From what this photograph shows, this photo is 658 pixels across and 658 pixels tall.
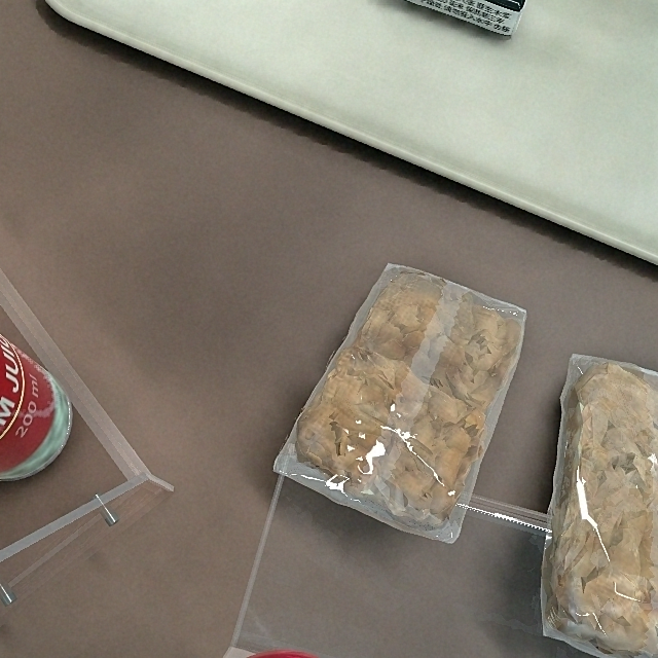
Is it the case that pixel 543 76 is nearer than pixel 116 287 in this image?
No

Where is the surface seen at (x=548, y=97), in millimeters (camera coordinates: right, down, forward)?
(108, -114, 374)

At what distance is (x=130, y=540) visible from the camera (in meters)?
0.310

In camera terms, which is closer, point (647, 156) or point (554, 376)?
point (554, 376)

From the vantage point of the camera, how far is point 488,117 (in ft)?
1.213

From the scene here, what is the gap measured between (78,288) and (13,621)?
0.139m

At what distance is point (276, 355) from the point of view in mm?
334

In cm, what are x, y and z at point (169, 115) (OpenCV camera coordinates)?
(-7.7, -10.2, 36.6)

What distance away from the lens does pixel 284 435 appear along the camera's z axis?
325 millimetres

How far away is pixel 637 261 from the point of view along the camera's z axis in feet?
1.163

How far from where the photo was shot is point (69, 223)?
34.8 centimetres

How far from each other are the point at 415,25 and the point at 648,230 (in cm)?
15.2

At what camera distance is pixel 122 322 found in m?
0.336

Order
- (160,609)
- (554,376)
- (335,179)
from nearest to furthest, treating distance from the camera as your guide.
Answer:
1. (160,609)
2. (554,376)
3. (335,179)

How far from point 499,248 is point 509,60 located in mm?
100

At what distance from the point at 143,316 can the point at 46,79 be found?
131mm

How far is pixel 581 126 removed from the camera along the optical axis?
14.58 inches

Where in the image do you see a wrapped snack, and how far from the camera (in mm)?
(430, 404), 276 mm
